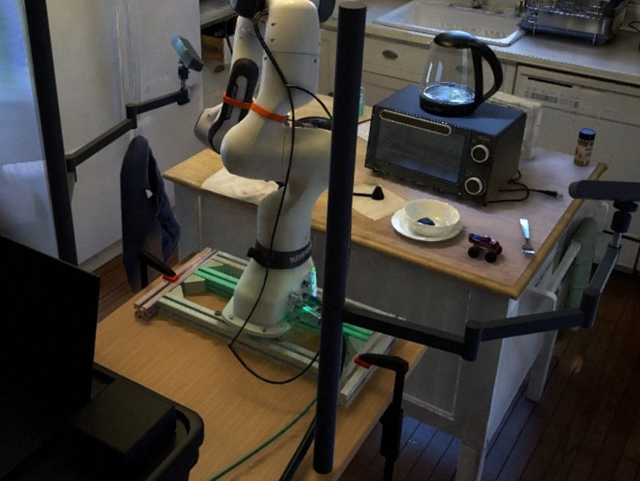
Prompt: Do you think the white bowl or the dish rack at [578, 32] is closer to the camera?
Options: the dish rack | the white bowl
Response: the white bowl

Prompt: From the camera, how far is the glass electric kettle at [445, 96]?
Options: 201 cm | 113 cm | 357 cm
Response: 201 cm

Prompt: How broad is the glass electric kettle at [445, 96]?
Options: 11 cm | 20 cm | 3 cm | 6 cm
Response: 20 cm

